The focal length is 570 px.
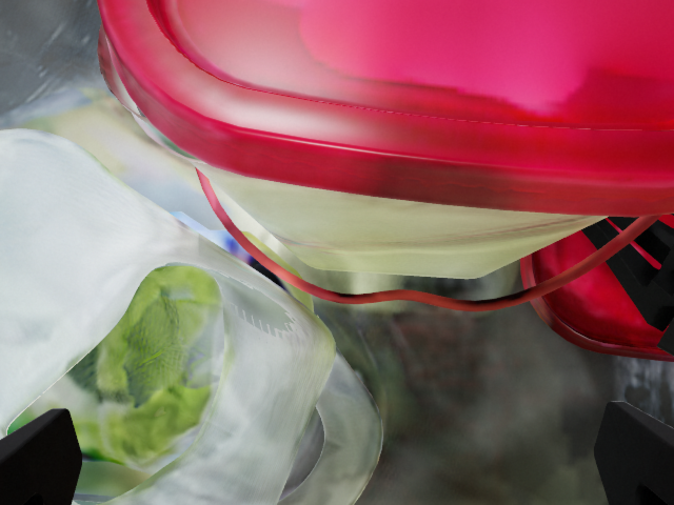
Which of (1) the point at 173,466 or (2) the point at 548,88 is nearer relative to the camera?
(2) the point at 548,88

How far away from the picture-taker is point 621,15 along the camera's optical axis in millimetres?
139

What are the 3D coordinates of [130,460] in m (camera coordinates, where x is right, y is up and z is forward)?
(-0.101, -0.102, 0.281)

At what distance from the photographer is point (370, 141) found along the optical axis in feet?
0.395

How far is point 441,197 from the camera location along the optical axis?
131mm

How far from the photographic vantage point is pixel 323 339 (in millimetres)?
254

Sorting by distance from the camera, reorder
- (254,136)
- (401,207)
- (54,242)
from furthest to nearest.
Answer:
(54,242) > (401,207) > (254,136)

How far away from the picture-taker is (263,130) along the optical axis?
0.121 metres

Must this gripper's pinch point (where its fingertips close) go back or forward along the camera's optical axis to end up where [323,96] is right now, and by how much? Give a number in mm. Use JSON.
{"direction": "forward", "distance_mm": 22}

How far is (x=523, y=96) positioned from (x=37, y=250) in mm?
180

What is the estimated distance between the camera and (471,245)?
24.2cm

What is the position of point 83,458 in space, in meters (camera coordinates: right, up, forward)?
(-0.125, -0.102, 0.284)

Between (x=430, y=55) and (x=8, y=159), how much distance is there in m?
0.214

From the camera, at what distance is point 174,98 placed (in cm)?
12.2

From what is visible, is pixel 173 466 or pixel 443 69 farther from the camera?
pixel 173 466

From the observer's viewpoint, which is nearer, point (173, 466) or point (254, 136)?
point (254, 136)

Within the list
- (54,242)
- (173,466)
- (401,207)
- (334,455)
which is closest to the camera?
(401,207)

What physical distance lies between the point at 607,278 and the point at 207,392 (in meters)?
0.229

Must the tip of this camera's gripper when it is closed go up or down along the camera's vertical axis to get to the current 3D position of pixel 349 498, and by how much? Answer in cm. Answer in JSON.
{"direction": "down", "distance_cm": 9.0}

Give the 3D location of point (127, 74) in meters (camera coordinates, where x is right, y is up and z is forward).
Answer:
(-0.047, 0.040, 0.129)

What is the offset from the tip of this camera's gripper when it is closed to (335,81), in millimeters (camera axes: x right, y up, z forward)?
(-1, 73, 23)

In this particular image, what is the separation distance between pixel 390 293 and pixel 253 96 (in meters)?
0.115

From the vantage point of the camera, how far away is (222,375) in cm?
25.3

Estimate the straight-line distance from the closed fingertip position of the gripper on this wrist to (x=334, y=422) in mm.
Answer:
192

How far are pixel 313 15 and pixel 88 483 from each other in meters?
0.248

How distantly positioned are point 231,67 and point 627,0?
0.098 m

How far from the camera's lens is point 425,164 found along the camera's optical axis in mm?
121
